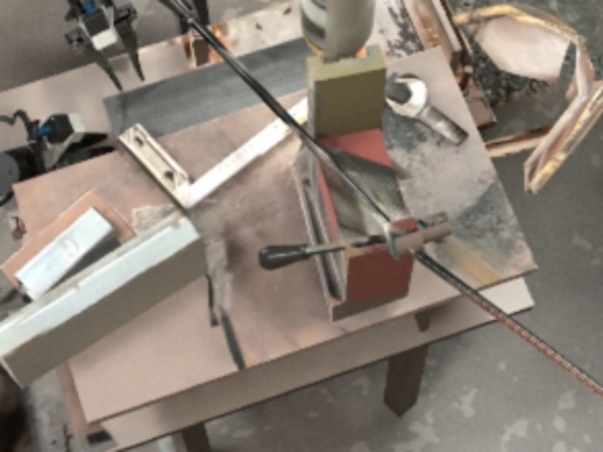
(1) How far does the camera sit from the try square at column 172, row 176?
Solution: 2.11 meters.
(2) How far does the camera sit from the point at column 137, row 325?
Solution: 2.05 meters.
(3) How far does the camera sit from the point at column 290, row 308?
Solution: 2.06 meters.
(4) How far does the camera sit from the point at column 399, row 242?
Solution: 1.79 meters.
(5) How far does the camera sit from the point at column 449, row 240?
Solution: 2.09 meters.
